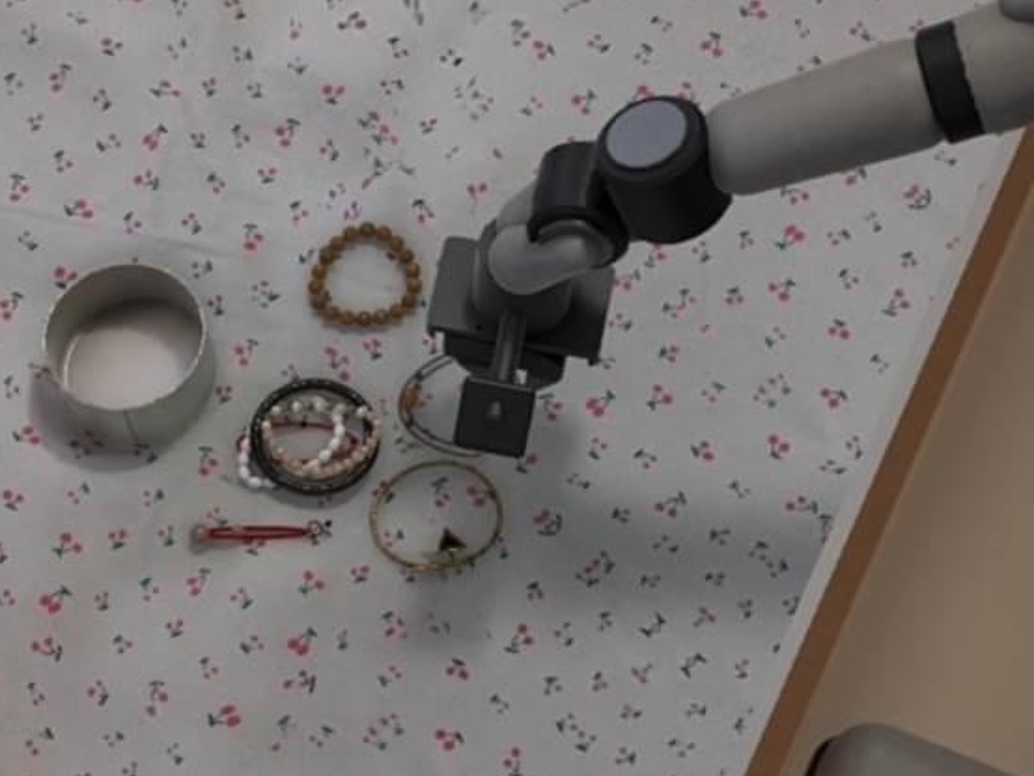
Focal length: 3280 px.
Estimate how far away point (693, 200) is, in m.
1.764
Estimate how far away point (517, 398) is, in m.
1.856
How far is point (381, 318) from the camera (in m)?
2.037
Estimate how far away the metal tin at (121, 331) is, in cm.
201.1
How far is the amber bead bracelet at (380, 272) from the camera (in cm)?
205.0
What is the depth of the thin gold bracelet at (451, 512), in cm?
198.3
